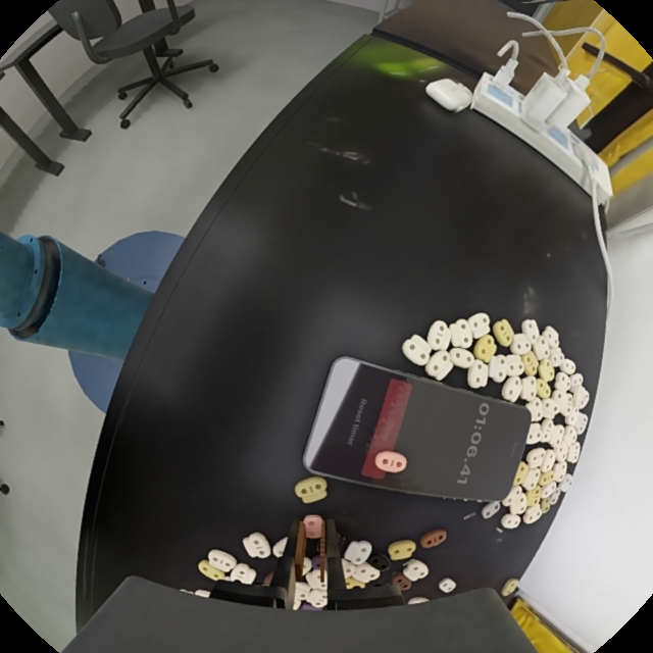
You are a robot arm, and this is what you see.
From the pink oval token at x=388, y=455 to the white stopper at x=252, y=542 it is 4 in.
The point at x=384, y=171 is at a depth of 8 in.
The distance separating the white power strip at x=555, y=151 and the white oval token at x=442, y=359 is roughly 12 in.
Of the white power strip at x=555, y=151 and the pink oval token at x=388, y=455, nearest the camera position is the pink oval token.
